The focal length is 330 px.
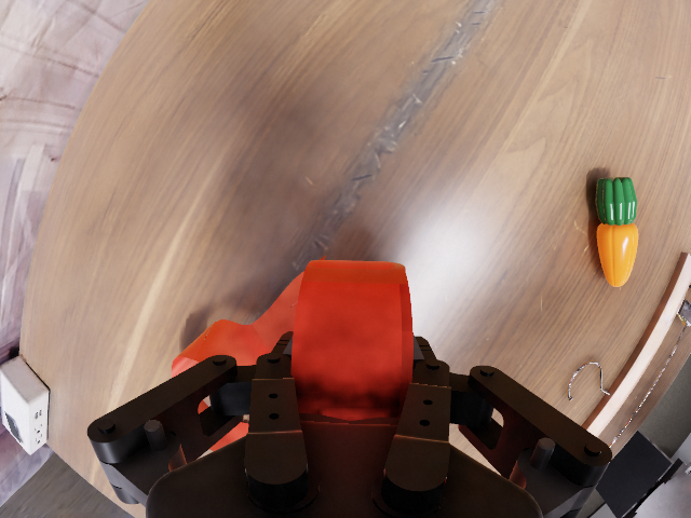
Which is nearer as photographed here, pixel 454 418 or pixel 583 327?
pixel 454 418

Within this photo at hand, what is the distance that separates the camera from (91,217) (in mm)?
244

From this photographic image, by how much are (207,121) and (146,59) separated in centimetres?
9.7

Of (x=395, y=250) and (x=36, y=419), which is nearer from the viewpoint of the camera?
(x=395, y=250)

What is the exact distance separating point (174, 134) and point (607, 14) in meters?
0.428

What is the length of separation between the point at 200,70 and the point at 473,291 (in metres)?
0.282

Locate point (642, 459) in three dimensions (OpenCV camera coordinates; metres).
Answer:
(0.552, 0.372, 0.351)

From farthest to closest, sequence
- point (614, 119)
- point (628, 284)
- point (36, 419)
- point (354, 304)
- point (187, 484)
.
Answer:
point (36, 419) > point (628, 284) > point (614, 119) > point (354, 304) > point (187, 484)

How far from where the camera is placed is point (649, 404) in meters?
0.261

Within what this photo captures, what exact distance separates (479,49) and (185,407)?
289 millimetres

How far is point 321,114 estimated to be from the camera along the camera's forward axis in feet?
0.737

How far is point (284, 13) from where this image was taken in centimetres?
21.0

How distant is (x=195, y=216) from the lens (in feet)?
0.790

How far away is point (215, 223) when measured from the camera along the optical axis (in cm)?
24.1

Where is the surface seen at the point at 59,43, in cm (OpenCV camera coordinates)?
(-23.0, -17.4, 15.3)

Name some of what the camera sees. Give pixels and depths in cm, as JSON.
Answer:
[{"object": "white box", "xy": [35, 408], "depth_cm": 25.6}, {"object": "wooden hanger", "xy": [613, 397], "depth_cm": 24.5}, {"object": "toy carrot", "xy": [623, 239], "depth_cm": 19.5}]

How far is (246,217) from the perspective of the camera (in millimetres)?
240

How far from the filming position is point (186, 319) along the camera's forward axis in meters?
0.256
